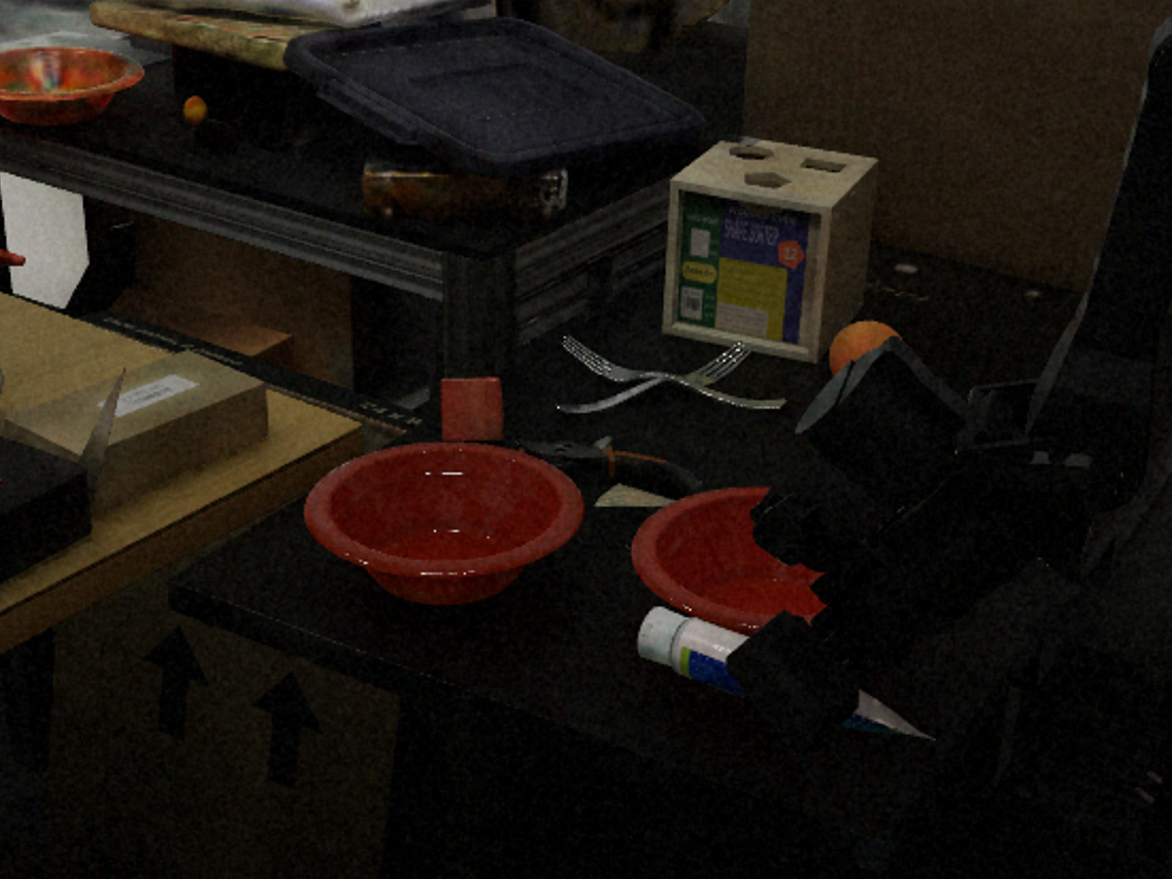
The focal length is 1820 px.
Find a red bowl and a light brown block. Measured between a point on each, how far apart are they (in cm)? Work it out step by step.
Red bowl: pixel (417, 526), depth ≈ 122.6 cm
Light brown block: pixel (128, 433), depth ≈ 118.8 cm
Offset in the image plane ≈ 19.3 cm
Depth offset = 122.6 - 118.8 = 3.8 cm
Total distance = sqrt(offset in the image plane^2 + depth offset^2) = sqrt(19.3^2 + 3.8^2) = 19.7 cm
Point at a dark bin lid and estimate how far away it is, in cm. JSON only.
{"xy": [377, 77], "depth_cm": 160.7}
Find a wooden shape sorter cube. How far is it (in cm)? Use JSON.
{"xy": [766, 277], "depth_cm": 151.3}
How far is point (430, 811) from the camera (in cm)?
211.0
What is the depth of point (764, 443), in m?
1.380
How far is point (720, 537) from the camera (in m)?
1.190
